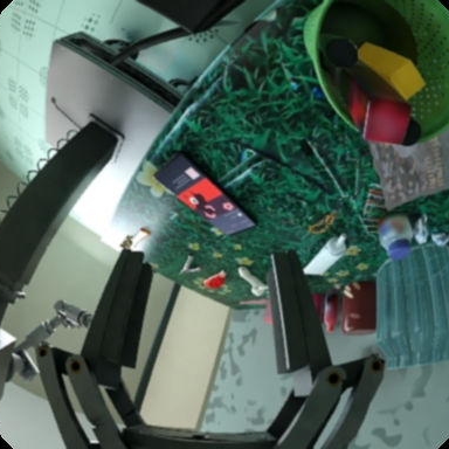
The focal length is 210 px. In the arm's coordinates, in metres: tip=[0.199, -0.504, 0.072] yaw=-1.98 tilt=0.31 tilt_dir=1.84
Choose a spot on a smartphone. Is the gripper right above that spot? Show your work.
Smartphone: at (193, 187)
Where the gripper would land: (252, 122)
Gap right in the image: about -0.072 m
Gap up in the image: about -0.104 m
Image right, in the arm's axes = (cos(yaw), sin(yaw)) = (cos(-1.98), sin(-1.98)) = (-0.398, -0.917)
Image up, in the arm's axes = (-sin(yaw), cos(yaw)) = (0.917, -0.398)
Move = gap right * image right + gap up * image up = -0.072 * (-0.398, -0.917) + (-0.104) * (0.917, -0.398) = (-0.067, 0.107) m
New position = tip + move = (0.199, -0.504) + (-0.067, 0.107) = (0.132, -0.397) m
Distance to move = sqrt((-0.067)^2 + 0.107^2) = 0.126 m
Lined up (within 0.02 m)? 0.126 >= 0.02, so no
